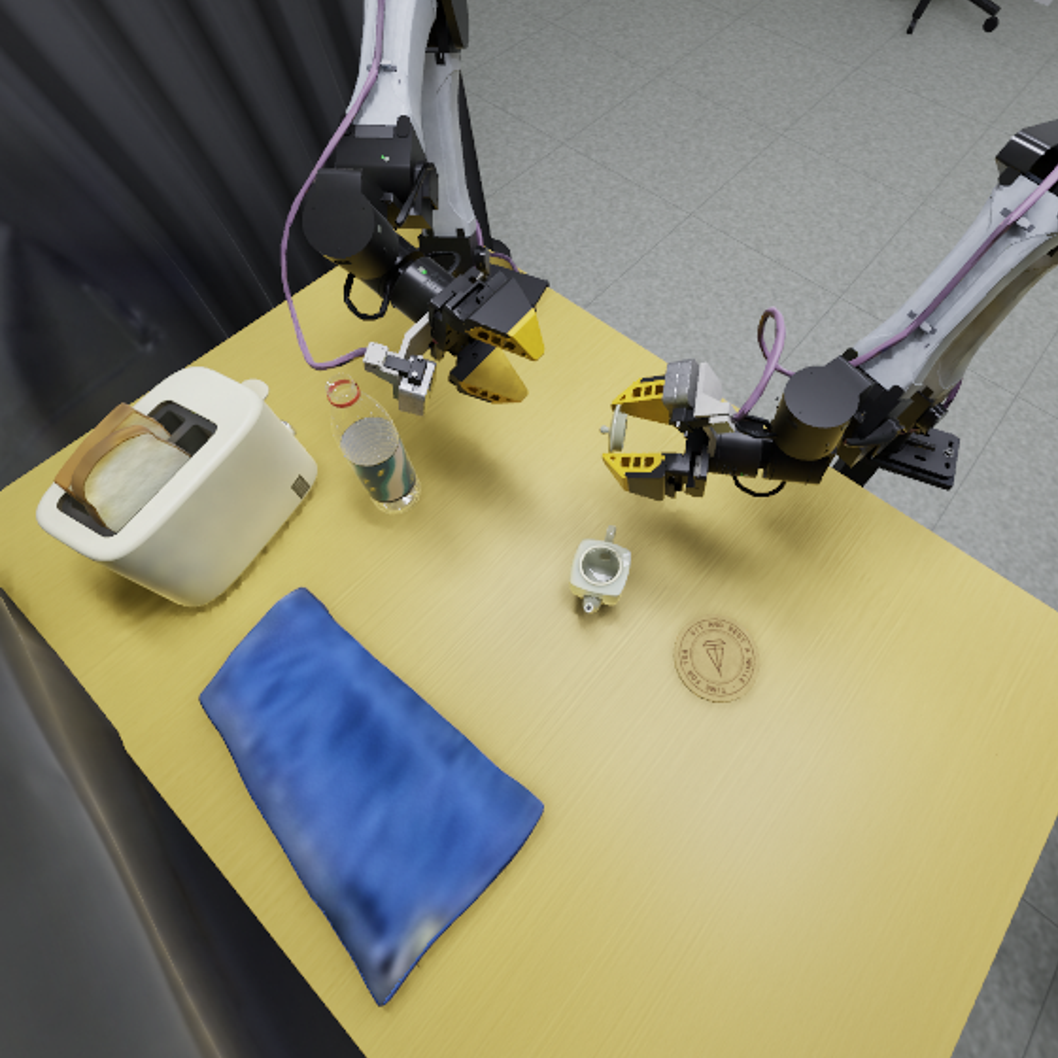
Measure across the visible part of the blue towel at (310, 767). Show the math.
Actual size ≈ 35.3 cm
Edge pixels: (212, 678), (466, 909)
Size in the image = √((466 - 212)² + (909 - 678)²) = 343 px
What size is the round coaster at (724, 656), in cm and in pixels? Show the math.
Actual size ≈ 9.7 cm
Edge pixels: (716, 614), (716, 702)
Size in the image = 702 - 614 = 88 px
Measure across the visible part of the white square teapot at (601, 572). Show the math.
Actual size ≈ 7.7 cm
Edge pixels: (583, 540), (617, 601)
Size in the image = √((617 - 583)² + (601 - 540)²) = 70 px
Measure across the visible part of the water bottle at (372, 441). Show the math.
Actual size ≈ 6.1 cm
Edge pixels: (344, 456), (396, 430)
Size in the image = √((396 - 344)² + (456 - 430)²) = 58 px
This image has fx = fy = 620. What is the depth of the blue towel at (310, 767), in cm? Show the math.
Depth = focal length × actual size / size in the image = 620 × 35.3 / 343 = 63.8 cm
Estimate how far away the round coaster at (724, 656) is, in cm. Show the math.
Depth = focal length × actual size / size in the image = 620 × 9.7 / 88 = 68.3 cm
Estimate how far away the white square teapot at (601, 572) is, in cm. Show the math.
Depth = focal length × actual size / size in the image = 620 × 7.7 / 70 = 68.2 cm
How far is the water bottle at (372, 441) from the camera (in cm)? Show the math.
Depth = focal length × actual size / size in the image = 620 × 6.1 / 58 = 65.2 cm
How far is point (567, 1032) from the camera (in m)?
0.541
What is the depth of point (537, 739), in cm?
65.3
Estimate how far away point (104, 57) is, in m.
0.931
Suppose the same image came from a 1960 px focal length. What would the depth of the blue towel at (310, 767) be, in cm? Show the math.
Depth = focal length × actual size / size in the image = 1960 × 35.3 / 343 = 201.7 cm
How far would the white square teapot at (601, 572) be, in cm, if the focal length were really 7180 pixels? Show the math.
Depth = focal length × actual size / size in the image = 7180 × 7.7 / 70 = 789.8 cm
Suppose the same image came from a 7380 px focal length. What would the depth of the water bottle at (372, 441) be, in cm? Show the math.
Depth = focal length × actual size / size in the image = 7380 × 6.1 / 58 = 776.2 cm
